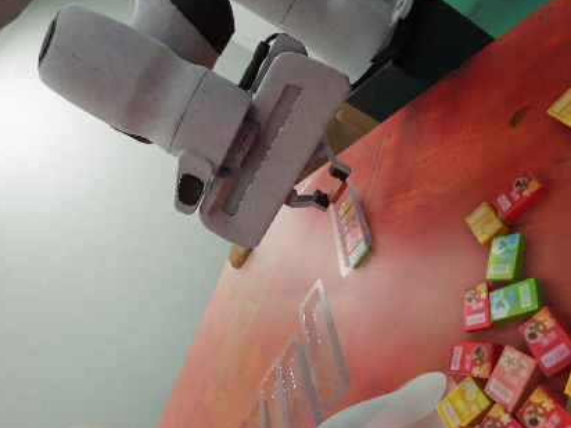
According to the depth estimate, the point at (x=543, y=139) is 22.3 cm from the camera.
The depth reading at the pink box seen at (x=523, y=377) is 16.6 cm.
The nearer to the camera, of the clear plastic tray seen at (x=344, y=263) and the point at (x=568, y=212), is the point at (x=568, y=212).
